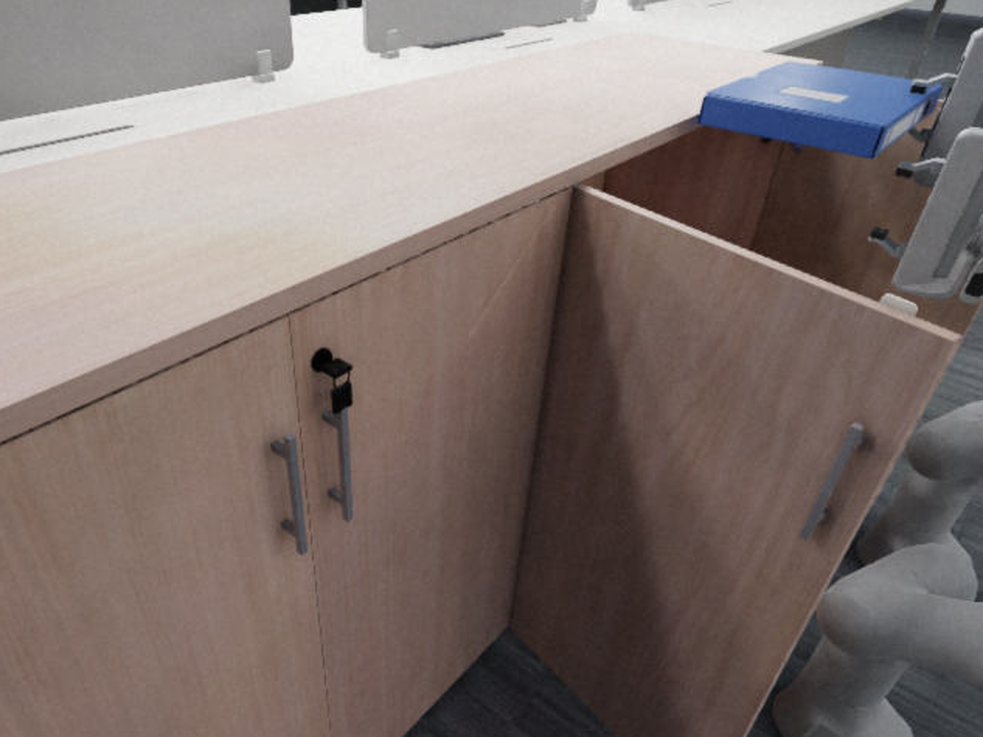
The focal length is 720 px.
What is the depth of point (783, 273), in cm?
67.5
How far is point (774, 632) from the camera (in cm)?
83.0
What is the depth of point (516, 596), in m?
1.278
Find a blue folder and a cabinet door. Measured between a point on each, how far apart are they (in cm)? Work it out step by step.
Blue folder: at (875, 115), depth ≈ 88.0 cm
Cabinet door: at (660, 593), depth ≈ 96.5 cm
Difference in the image plane ≈ 65.0 cm
Depth difference = 96.5 - 88.0 = 8.5 cm
Total distance = √(difference in the image plane² + depth difference²) = √(65.0² + 8.5²) = 65.6 cm
